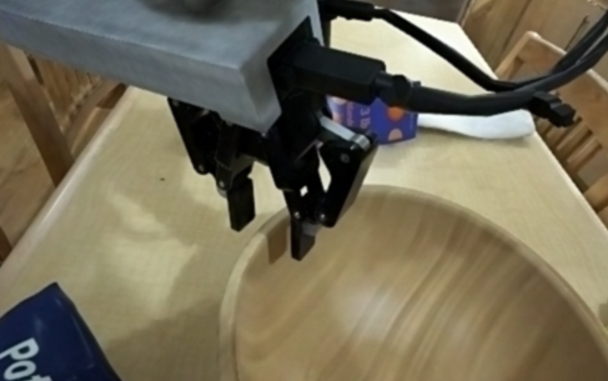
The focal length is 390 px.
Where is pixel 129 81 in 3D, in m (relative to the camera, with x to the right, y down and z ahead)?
(-0.056, -0.035, 0.126)

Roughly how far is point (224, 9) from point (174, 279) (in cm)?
34.0

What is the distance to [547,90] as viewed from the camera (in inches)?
5.04

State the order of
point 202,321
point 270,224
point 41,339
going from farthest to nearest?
point 202,321, point 270,224, point 41,339

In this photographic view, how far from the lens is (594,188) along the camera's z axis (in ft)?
2.058

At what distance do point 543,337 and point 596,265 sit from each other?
0.917ft

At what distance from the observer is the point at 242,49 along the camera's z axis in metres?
0.093

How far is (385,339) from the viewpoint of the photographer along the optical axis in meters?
0.377

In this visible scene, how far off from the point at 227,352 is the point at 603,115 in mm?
761

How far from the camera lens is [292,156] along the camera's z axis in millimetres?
225

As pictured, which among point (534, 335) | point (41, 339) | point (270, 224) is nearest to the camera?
point (41, 339)

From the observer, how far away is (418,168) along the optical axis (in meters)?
0.601

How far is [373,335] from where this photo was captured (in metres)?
0.378

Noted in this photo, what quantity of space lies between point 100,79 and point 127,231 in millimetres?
757

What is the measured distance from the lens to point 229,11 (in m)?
0.104

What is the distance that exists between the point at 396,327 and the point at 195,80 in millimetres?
341

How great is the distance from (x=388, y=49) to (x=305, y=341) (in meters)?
0.761

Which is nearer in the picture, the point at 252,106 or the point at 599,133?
the point at 252,106

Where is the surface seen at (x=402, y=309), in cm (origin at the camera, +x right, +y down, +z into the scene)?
(9.6, 11.5, 38.7)

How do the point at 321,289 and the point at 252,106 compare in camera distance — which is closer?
the point at 252,106

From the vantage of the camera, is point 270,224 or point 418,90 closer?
point 418,90

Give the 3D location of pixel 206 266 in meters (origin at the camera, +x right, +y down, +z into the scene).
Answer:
(-0.100, 0.078, 0.415)

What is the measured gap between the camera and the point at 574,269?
505mm
